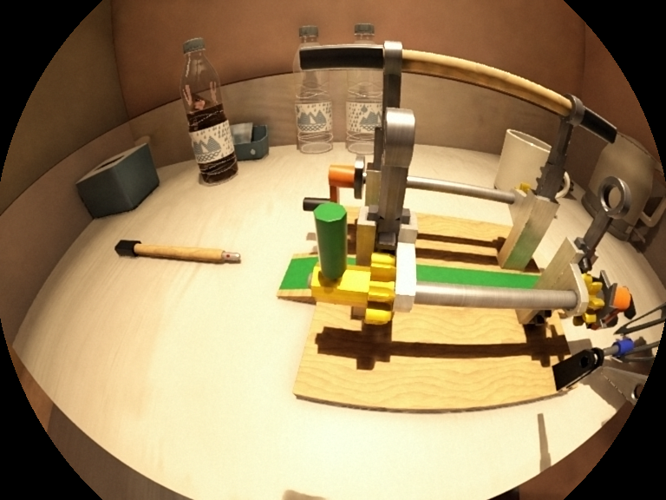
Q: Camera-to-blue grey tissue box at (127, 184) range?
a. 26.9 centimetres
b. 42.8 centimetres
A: a
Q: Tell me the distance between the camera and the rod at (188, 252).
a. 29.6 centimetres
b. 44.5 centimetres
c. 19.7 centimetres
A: c
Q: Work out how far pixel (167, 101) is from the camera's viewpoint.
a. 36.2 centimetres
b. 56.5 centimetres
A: a
